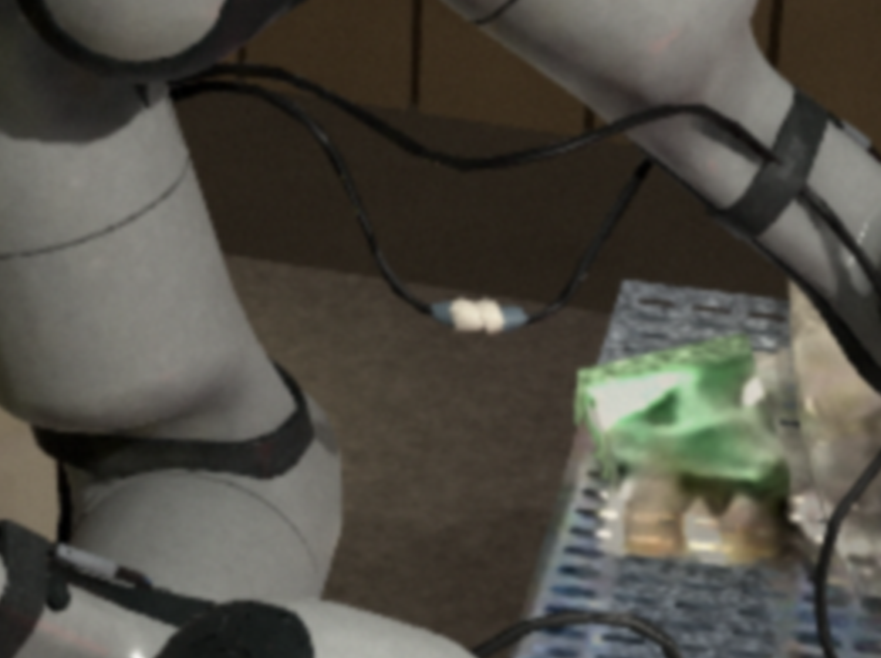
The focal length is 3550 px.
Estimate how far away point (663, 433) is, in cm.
212.5
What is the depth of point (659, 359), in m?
2.189
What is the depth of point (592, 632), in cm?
200.4
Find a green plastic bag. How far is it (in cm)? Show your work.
Position in the image: (666, 403)
Opposite edges: (604, 462), (772, 424)
Size in pixels = √((772 − 604)² + (462 − 424)²) = 172 px
Physical size ≈ 10.6 cm
Depth = focal length × physical size ÷ size in pixels = 3550 × 10.6 ÷ 172 = 218.8 cm
